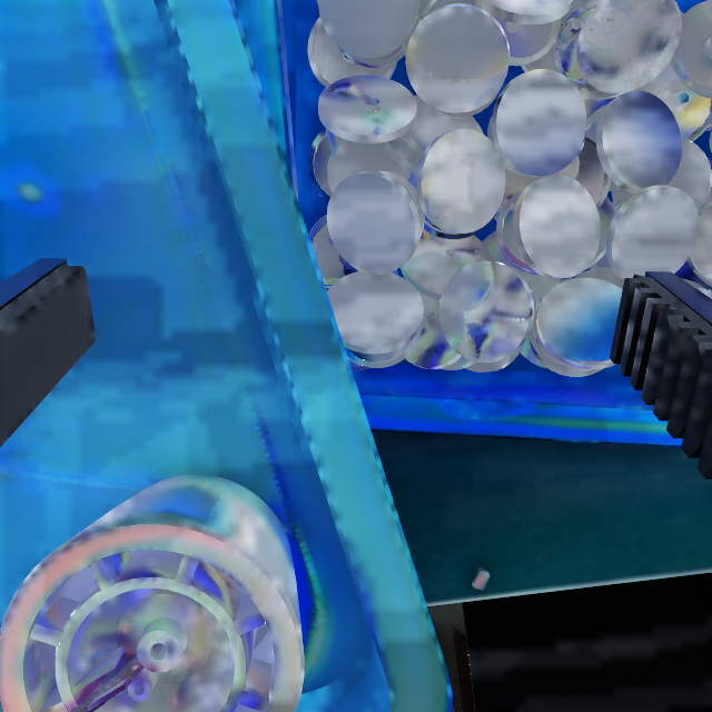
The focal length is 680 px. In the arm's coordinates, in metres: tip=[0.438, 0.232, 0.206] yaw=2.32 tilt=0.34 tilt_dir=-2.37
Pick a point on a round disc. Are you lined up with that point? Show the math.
Round disc: at (655, 150)
Where the gripper would land: (359, 303)
Gap right in the picture ≈ 0.094 m
Gap up in the picture ≈ 0.051 m
Picture right, in the arm's axes = (cos(yaw), sin(yaw)) = (cos(2.32), sin(2.32)) = (-0.681, 0.732)
Picture up, in the arm's axes = (-sin(yaw), cos(yaw)) = (-0.732, -0.681)
Move = gap right × picture right + gap up × picture up = 0.094 × (-0.681, 0.732) + 0.051 × (-0.732, -0.681) = (-0.101, 0.034) m
Target = tip + move = (0.438, 0.232) + (-0.101, 0.034) = (0.337, 0.266) m
Length of the move = √((-0.101)² + 0.034²) = 0.107 m
Lined up (within 0.02 m)? 0.107 ≥ 0.02, so no
